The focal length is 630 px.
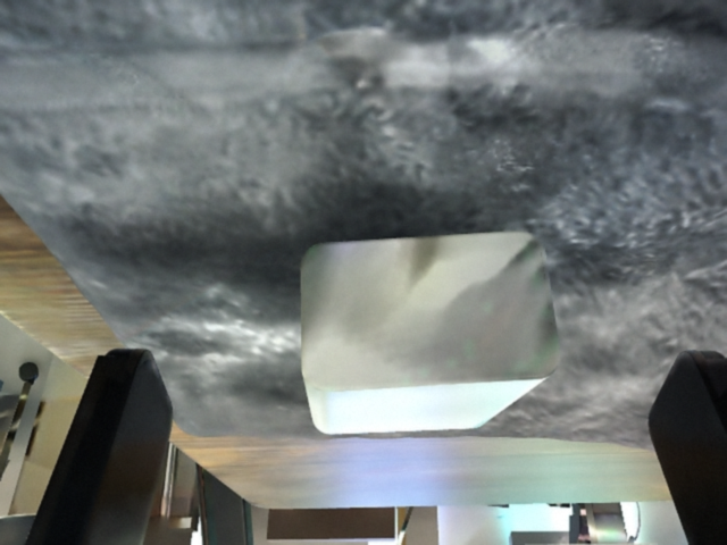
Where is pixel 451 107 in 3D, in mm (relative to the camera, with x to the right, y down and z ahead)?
(13, -25, 95)

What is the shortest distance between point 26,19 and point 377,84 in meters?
0.046

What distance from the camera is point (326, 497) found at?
39.7 cm

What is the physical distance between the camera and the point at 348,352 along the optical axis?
91 mm

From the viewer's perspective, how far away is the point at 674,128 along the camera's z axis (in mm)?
94

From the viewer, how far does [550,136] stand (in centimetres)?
9.7

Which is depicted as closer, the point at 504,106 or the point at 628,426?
the point at 504,106

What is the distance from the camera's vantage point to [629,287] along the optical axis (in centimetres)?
13.0

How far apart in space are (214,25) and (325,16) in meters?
0.014

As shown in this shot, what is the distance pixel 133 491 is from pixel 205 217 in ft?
0.152

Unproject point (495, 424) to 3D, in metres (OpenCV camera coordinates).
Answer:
(0.037, 0.042, 0.176)

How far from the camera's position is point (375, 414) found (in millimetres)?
111

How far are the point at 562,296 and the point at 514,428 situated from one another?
0.194 feet

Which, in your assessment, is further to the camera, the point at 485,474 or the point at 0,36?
the point at 485,474

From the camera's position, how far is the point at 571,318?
0.138 m

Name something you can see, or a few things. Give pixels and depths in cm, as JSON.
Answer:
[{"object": "white charger", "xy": [368, 324], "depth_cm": 9.2}]

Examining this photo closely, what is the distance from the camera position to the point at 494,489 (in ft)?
1.233

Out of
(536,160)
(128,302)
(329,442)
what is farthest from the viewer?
(329,442)
